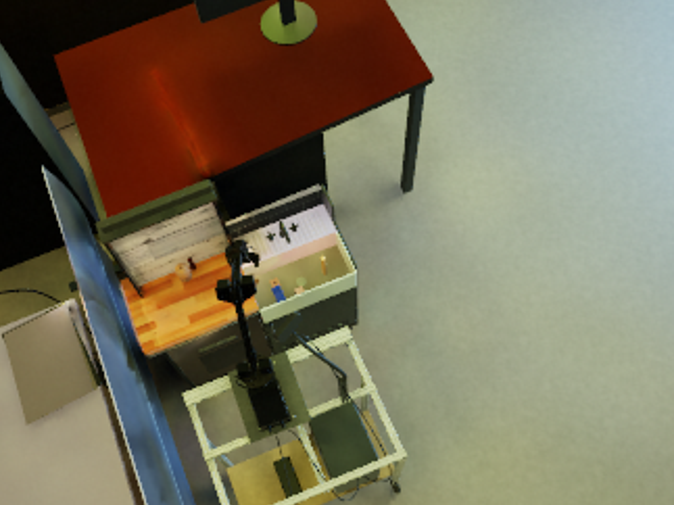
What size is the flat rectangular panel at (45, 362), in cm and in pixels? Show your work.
Actual size ≈ 22.2 cm
Edges: (14, 377), (85, 345)
Size in the image = √((85 − 14)² + (377 − 345)²) = 78 px
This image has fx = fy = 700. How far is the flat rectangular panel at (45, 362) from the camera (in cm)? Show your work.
Distance = focal length × actual size / size in the image = 700 × 22.2 / 78 = 199.2 cm
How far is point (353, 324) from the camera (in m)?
2.748
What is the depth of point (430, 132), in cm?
307.8
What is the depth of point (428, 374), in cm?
265.7
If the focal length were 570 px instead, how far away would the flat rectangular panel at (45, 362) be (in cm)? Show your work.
Distance = focal length × actual size / size in the image = 570 × 22.2 / 78 = 162.2 cm
